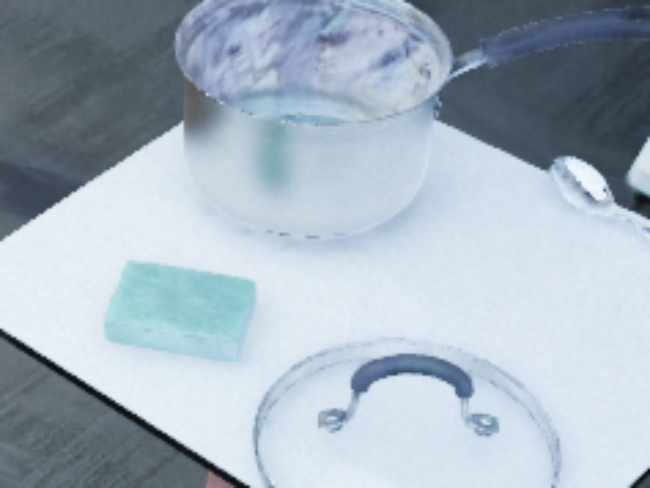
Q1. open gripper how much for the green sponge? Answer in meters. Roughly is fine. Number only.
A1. 0.08

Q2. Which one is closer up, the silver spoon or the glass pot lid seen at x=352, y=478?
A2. glass pot lid

